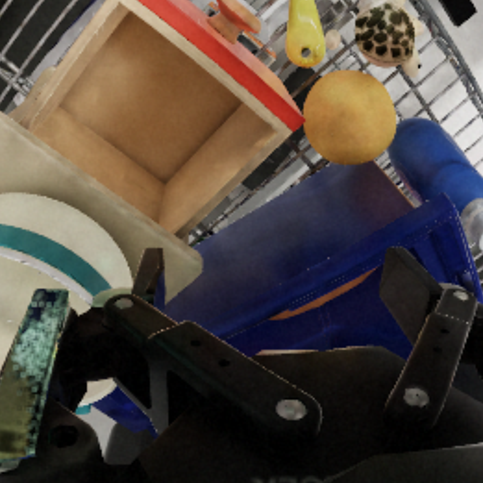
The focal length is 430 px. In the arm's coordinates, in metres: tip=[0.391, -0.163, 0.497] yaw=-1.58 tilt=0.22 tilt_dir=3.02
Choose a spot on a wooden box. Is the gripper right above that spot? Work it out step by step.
Wooden box: at (137, 137)
Spot straight below the gripper: (226, 40)
Error right in the picture ≈ -0.079 m
Error up in the picture ≈ -0.013 m
Picture right, in the arm's axes = (cos(yaw), sin(yaw)) = (cos(-1.58), sin(-1.58)) = (-0.009, -1.000)
Picture up, in the arm's axes = (-sin(yaw), cos(yaw)) = (1.000, -0.009)
Move = error right · picture right + error up · picture up = -0.079 · (-0.009, -1.000) + (-0.013) · (1.000, -0.009) = (-0.012, 0.079) m
New position = tip + move = (0.391, -0.163) + (-0.012, 0.079) = (0.379, -0.084) m
Length of the move = √((-0.012)² + 0.079²) = 0.080 m
Lined up (within 0.02 m)? 0.080 ≥ 0.02, so no
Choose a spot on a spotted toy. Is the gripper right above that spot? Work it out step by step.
Spotted toy: at (378, 28)
Spot straight below the gripper: (226, 40)
Error right in the picture ≈ 0.083 m
Error up in the picture ≈ 0.077 m
Picture right, in the arm's axes = (cos(yaw), sin(yaw)) = (cos(-1.58), sin(-1.58)) = (-0.009, -1.000)
Picture up, in the arm's axes = (-sin(yaw), cos(yaw)) = (1.000, -0.009)
Move = error right · picture right + error up · picture up = 0.083 · (-0.009, -1.000) + 0.077 · (1.000, -0.009) = (0.076, -0.084) m
New position = tip + move = (0.391, -0.163) + (0.076, -0.084) = (0.467, -0.247) m
Length of the move = √(0.076² + (-0.084)²) = 0.113 m
Lined up (within 0.02 m)? 0.113 ≥ 0.02, so no
